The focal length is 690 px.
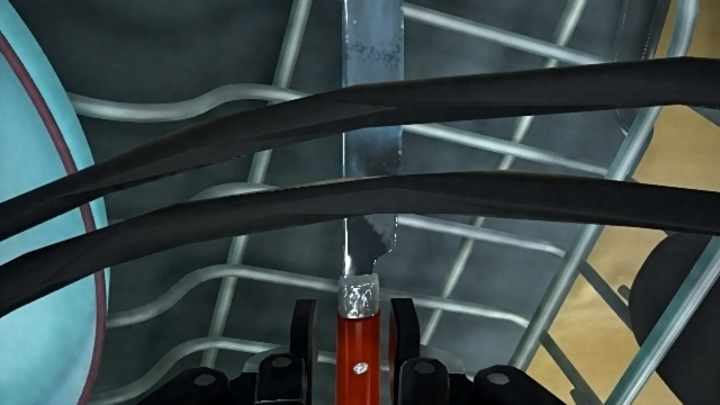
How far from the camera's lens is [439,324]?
0.278 m

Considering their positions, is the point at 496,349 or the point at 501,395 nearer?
the point at 501,395

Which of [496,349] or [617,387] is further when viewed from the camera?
[496,349]

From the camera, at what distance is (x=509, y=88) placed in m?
0.046

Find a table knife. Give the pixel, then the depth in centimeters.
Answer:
[356,361], 22.6 centimeters

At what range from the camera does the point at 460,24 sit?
0.180m

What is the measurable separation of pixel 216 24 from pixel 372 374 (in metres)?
0.122

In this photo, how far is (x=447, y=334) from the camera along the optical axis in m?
0.282

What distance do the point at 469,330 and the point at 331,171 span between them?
0.319 ft

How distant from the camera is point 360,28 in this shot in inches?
6.92

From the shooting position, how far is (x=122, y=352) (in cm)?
25.7

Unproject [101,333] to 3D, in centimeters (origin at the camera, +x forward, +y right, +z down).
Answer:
(14.5, -5.4, 2.8)

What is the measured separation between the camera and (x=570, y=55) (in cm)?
18.8

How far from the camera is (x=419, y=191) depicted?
5.0cm

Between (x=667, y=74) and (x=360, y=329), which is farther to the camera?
(x=360, y=329)

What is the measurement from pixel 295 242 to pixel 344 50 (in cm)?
8.7

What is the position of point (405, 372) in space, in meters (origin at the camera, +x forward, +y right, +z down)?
(0.172, 0.011, 0.042)
